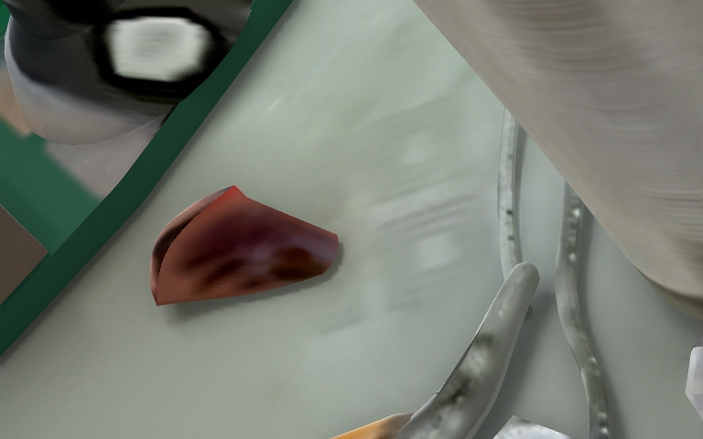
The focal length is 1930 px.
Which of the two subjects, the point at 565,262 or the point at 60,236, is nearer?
the point at 565,262

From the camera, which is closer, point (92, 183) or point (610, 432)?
point (610, 432)

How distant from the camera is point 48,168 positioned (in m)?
0.459

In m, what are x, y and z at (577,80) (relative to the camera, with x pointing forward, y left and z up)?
(0.289, -0.034, 0.021)

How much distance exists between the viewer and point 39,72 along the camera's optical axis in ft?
1.495

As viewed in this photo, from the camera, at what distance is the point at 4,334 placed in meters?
0.439

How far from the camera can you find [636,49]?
0.284 metres

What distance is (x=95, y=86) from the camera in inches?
17.62

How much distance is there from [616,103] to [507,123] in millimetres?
105

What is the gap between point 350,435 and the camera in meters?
0.361

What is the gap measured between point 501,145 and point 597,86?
106 mm

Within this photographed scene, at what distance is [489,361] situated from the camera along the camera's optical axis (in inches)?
14.01

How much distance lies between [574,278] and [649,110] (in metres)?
0.077

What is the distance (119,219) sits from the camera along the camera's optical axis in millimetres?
446

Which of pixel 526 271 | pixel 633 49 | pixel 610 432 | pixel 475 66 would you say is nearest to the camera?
pixel 633 49

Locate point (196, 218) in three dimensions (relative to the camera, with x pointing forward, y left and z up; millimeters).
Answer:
(412, 33, 0)

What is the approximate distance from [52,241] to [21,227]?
11mm

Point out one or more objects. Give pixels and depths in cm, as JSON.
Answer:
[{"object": "thin translucent cord", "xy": [503, 232], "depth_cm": 38.3}]
